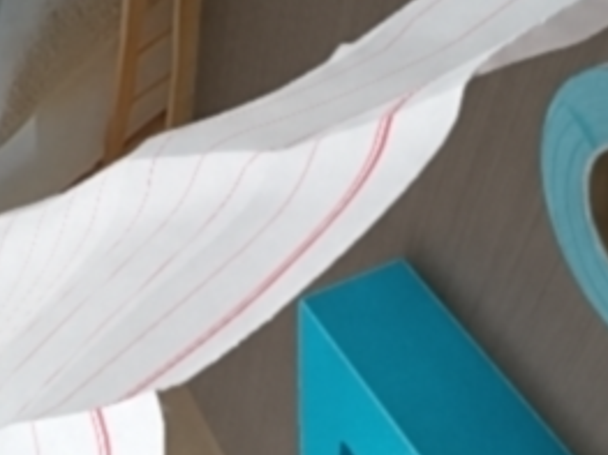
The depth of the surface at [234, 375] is one hundred five centimetres.
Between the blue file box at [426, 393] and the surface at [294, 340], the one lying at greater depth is the surface at [294, 340].
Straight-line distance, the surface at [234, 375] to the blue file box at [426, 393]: forty-two centimetres.
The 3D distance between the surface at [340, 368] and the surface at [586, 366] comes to thirteen centimetres.
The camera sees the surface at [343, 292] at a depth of sixty-nine centimetres.
